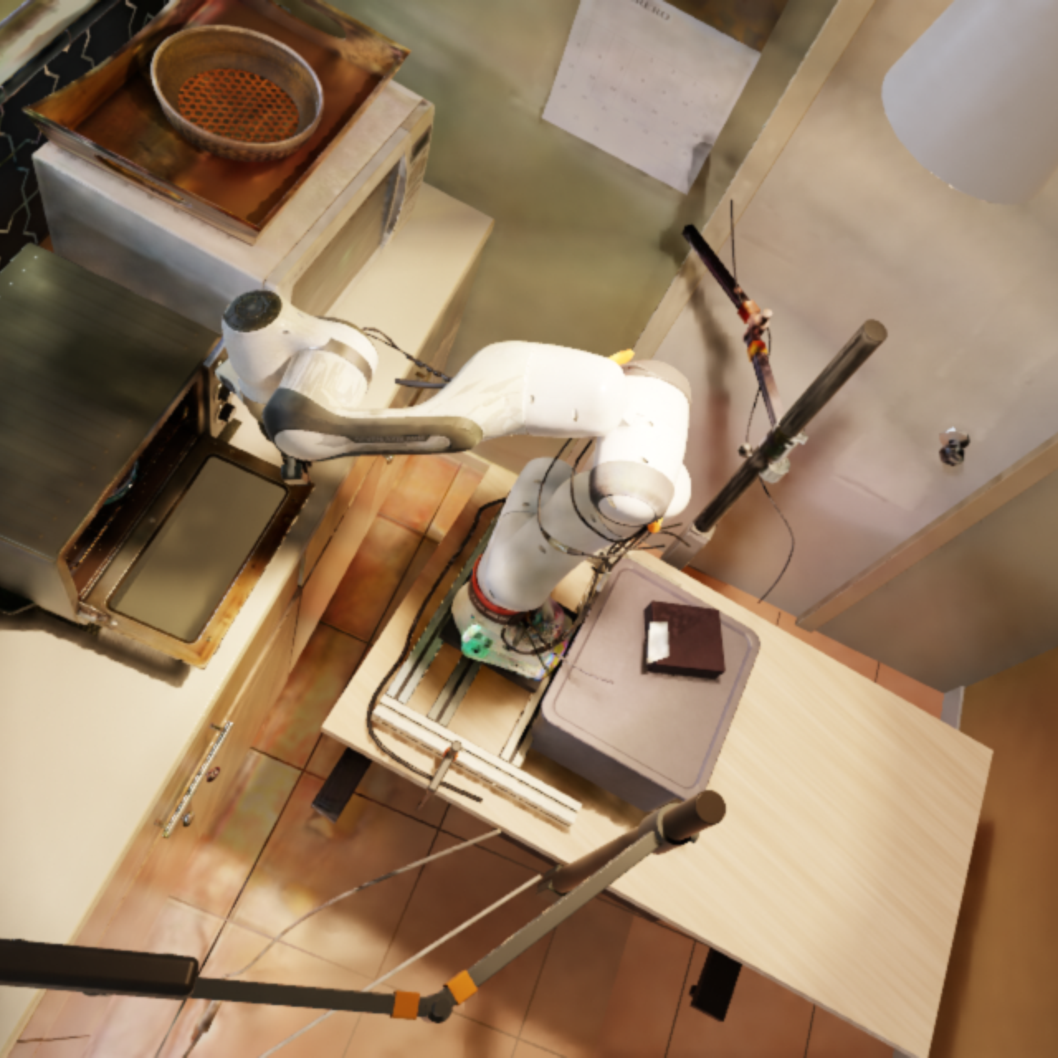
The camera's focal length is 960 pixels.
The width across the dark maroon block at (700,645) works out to 0.14 metres.
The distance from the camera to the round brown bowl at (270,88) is 1.57 metres.
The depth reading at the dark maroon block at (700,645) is 1.63 metres.
